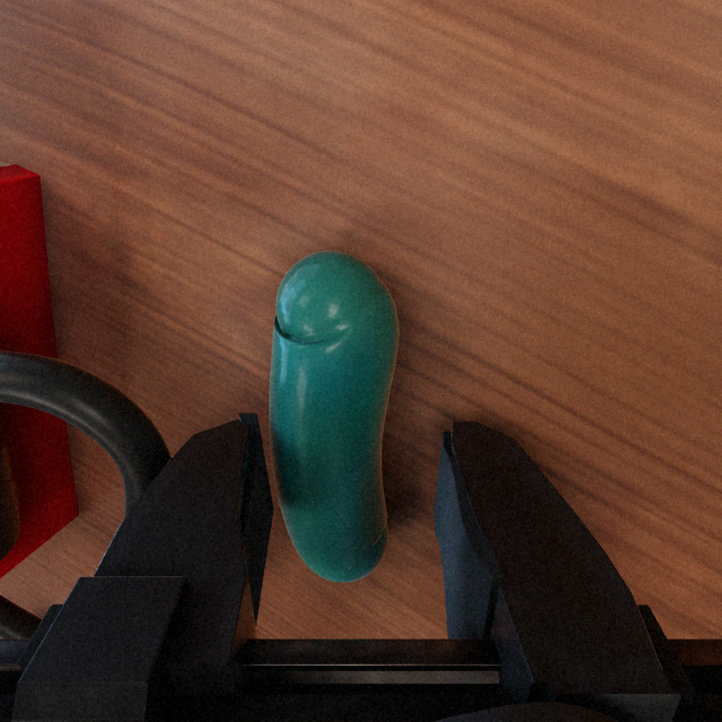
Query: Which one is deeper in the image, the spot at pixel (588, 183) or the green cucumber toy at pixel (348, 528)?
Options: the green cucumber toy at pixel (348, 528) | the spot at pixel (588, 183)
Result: the green cucumber toy at pixel (348, 528)
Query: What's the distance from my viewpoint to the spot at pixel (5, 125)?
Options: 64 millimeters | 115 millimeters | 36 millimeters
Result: 115 millimeters
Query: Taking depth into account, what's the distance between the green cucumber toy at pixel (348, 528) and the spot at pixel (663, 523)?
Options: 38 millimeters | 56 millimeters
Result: 56 millimeters
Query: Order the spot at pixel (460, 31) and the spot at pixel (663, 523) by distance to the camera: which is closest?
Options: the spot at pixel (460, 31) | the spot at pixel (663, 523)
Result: the spot at pixel (460, 31)
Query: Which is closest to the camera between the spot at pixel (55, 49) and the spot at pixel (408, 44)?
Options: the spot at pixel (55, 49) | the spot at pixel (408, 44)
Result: the spot at pixel (408, 44)
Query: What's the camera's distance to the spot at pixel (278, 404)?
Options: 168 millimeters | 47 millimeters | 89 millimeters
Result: 89 millimeters
